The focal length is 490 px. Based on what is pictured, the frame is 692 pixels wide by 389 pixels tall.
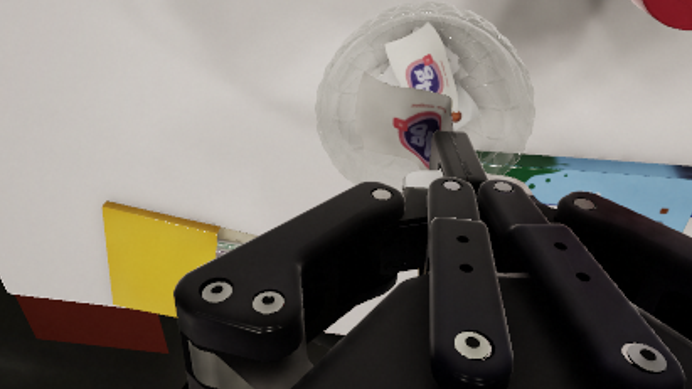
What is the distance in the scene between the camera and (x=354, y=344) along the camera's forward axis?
82 mm

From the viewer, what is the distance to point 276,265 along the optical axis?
0.309ft

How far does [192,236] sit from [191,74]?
141 mm

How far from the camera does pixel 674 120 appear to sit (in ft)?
1.020

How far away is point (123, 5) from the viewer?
1.023 feet

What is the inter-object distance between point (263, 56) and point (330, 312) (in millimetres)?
243

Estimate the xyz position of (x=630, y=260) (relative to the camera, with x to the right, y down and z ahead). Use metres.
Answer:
(0.069, 0.016, 0.117)

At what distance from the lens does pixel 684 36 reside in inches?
10.99

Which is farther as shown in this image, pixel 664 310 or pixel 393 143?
pixel 393 143

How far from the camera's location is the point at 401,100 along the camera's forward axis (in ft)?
0.572

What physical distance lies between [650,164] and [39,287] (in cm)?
54.5

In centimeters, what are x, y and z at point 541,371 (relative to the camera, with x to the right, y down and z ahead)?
(3.1, 2.8, 7.8)

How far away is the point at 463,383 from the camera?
69mm

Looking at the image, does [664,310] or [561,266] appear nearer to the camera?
[561,266]

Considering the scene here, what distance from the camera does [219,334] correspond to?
8.4 centimetres

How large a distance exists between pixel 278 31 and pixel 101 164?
0.188 meters
